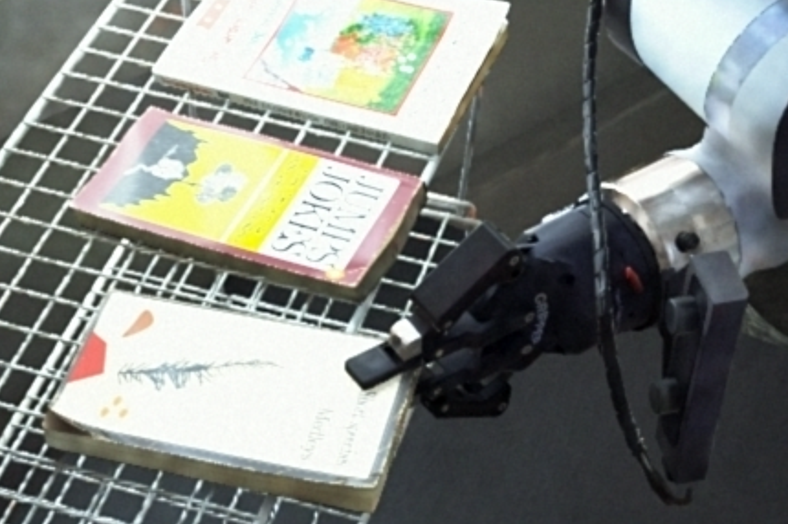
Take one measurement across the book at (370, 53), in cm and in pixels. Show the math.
Actual span ≈ 19.7 cm
Edges: (196, 10), (483, 82)
Span in the image = √((483 − 196)² + (82 − 10)²) = 296 px
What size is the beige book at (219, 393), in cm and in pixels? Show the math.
Actual span ≈ 17.9 cm
Edges: (71, 363), (401, 431)
Span in the image = √((401 − 71)² + (431 − 363)²) = 337 px
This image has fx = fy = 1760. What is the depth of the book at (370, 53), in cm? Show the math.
Depth = focal length × actual span / span in the image = 1760 × 19.7 / 296 = 117.1 cm
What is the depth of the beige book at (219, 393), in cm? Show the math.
Depth = focal length × actual span / span in the image = 1760 × 17.9 / 337 = 93.5 cm
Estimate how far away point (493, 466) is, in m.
1.413
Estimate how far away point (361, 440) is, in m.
0.896
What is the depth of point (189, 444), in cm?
89.3
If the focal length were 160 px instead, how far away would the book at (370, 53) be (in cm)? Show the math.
Depth = focal length × actual span / span in the image = 160 × 19.7 / 296 = 10.6 cm
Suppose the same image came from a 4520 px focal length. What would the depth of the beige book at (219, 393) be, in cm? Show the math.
Depth = focal length × actual span / span in the image = 4520 × 17.9 / 337 = 240.1 cm
